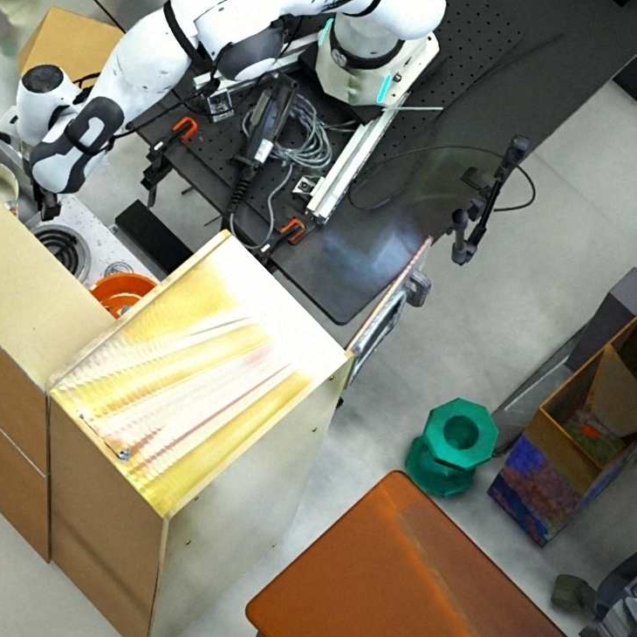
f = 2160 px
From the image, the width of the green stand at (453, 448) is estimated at 0.4 ft.
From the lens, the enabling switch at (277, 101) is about 12.1 ft away.
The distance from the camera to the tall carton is 12.3 ft.
